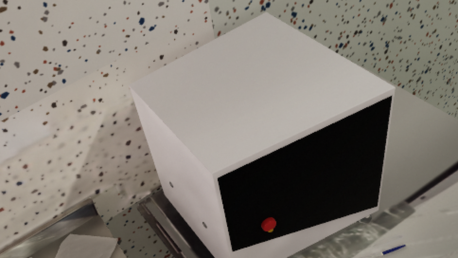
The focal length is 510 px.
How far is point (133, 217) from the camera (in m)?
1.922
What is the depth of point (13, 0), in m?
1.243
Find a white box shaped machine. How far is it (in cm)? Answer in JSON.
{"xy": [235, 144], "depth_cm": 120.5}
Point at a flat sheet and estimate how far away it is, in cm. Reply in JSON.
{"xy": [86, 250], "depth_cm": 161.2}
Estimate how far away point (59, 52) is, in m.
1.385
